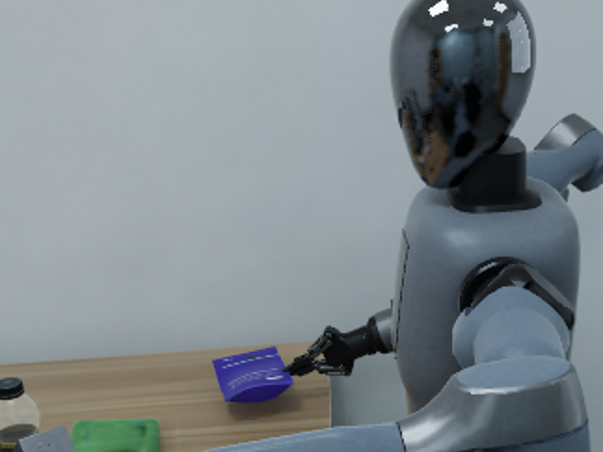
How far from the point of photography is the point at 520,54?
1.425 m

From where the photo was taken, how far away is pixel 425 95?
1433 millimetres

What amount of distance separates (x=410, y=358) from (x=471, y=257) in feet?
0.551

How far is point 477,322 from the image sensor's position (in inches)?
50.27

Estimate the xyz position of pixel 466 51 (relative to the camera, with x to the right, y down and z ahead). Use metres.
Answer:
(0.186, -0.197, 1.409)

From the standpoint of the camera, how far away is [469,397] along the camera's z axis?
97.2 centimetres

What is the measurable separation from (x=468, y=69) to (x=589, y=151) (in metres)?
0.580

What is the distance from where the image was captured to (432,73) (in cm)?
142.1

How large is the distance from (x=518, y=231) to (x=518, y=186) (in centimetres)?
7.5

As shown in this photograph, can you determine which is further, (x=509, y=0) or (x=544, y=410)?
(x=509, y=0)

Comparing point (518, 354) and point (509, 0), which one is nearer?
point (518, 354)

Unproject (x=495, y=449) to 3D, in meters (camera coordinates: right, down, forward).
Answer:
(0.157, 0.180, 0.985)

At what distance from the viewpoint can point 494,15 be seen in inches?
55.48

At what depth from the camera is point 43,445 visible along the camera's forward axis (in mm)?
1050

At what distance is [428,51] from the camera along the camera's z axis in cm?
141.7

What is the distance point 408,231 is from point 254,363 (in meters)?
0.768

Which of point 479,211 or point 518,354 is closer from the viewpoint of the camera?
point 518,354

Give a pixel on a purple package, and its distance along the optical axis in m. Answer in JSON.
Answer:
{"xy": [261, 367], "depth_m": 2.205}
